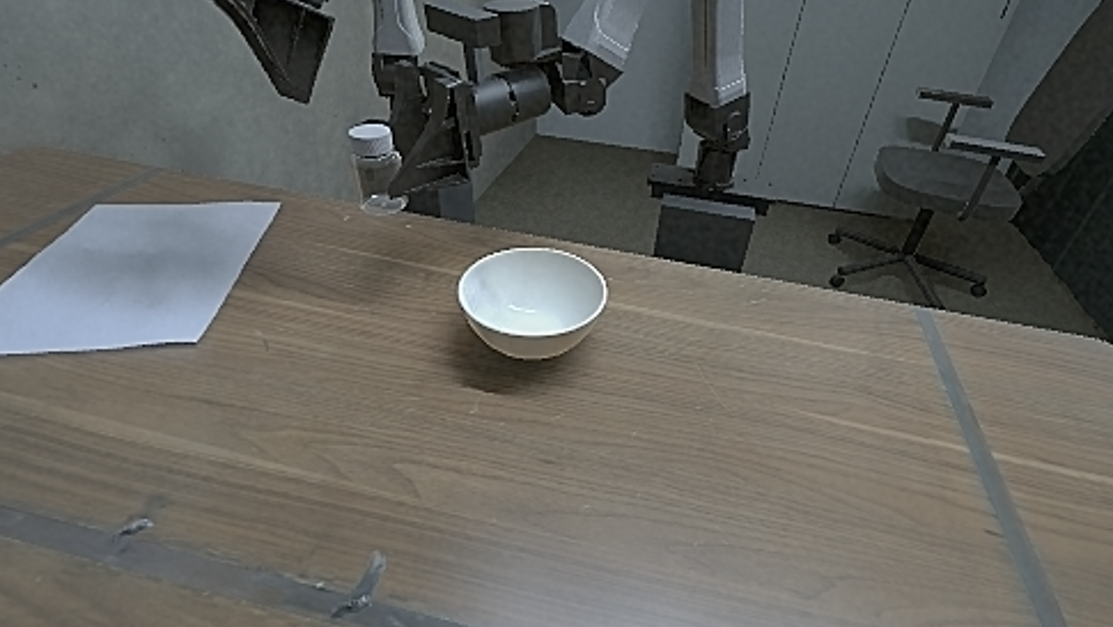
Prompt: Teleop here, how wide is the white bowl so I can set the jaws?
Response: Approximately 0.138 metres.

